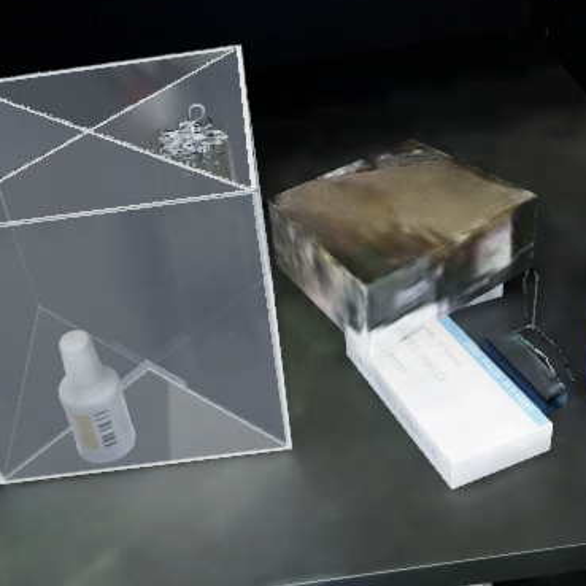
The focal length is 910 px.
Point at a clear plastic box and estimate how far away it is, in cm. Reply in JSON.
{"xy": [170, 345], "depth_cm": 41.4}
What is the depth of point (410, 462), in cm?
44.4
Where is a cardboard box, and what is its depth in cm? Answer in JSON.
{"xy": [394, 261], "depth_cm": 45.9}
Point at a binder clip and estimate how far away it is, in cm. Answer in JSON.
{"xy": [551, 393], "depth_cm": 45.1}
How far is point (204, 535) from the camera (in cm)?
42.7
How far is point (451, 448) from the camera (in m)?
0.423
